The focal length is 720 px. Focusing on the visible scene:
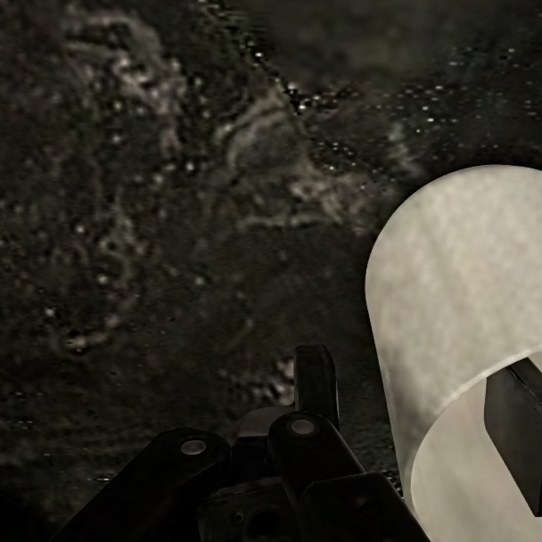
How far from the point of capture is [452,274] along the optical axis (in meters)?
0.171

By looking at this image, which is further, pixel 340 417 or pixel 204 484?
pixel 340 417

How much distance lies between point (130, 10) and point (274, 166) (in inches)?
2.34

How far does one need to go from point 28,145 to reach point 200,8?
0.065 metres

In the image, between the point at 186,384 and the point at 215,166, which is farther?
the point at 186,384

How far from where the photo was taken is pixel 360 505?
0.094 meters

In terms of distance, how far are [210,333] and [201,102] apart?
0.272ft

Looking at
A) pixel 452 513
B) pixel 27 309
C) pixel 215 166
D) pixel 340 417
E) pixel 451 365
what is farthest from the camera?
pixel 340 417

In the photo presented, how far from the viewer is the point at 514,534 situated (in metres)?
0.188

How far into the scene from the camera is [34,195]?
218 mm

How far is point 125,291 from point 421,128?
0.356ft

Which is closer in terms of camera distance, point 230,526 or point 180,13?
point 230,526

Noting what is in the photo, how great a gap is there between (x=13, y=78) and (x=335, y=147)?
0.305 feet

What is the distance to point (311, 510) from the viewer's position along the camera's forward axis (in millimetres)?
98

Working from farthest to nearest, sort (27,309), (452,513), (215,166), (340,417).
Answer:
(340,417) > (27,309) > (215,166) > (452,513)

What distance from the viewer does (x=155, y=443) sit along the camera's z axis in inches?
4.71

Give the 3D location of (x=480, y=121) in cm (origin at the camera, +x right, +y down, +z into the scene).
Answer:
(6.1, -4.4, 20.7)

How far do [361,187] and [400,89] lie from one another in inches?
1.27

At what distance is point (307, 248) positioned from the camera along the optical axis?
0.754 feet

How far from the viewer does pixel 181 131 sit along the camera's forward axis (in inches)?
8.17

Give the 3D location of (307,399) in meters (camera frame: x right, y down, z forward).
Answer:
(0.007, 0.025, 0.140)

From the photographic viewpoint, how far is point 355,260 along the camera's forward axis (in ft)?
0.763

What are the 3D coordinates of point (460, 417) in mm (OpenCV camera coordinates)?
(59, 45, 221)
